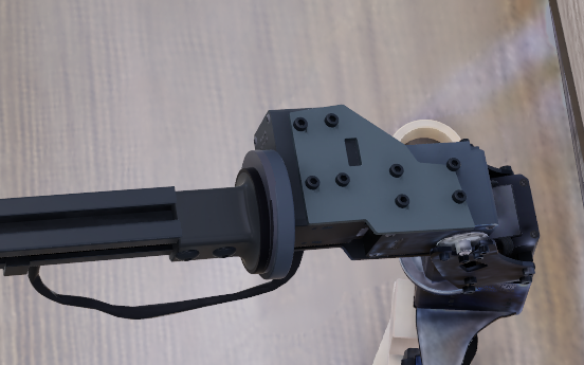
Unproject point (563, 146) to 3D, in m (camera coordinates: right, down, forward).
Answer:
(0.144, -0.019, 1.039)

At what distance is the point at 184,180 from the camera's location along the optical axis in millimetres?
1031

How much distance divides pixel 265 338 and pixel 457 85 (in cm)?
17.3

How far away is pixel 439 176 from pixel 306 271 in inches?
11.26

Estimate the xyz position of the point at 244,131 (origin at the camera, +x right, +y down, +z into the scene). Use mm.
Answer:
(-25, -27, 1041)

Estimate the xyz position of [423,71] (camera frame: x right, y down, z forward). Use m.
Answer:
(0.070, -0.059, 1.054)

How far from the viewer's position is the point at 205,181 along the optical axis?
40.59 inches

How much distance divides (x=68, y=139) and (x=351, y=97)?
0.494 ft

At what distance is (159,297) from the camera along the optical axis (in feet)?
3.310

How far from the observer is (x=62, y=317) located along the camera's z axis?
100.5 cm

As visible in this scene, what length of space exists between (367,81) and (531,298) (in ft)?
0.480

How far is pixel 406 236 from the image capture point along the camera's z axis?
2.410 ft

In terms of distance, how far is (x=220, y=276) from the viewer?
1.013 m

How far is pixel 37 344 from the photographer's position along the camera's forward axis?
100.0 cm

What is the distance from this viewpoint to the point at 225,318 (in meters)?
1.005

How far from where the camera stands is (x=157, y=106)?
1.045 metres

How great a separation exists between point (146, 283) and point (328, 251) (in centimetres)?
9.5
